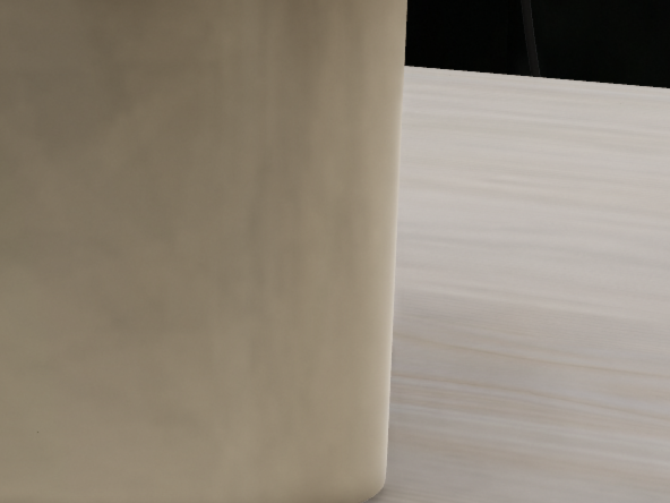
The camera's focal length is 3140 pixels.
Which is the far one, the surface at (645, 239) or the surface at (39, 460)? Tell me briefly. Probably the surface at (645, 239).
Which is the far one, the surface at (624, 81) or the surface at (664, 478)? Tell me briefly. Probably the surface at (624, 81).
Now find how far the surface at (320, 355) is from the surface at (624, 81). Tell me briefly. Close to 1654 millimetres.
How far is the surface at (664, 478) located from the surface at (645, 239)? Tell me briefly. The distance is about 218 millimetres.
1000 millimetres — is the surface at (215, 56) closer than that to the camera? yep
What's the distance between the surface at (39, 460) and the surface at (291, 484)? Tell me briefly. My estimate is 40 millimetres.
Compute the depth of the surface at (291, 484) in camera coordinates. Tell me briefly. Looks like 502 millimetres.
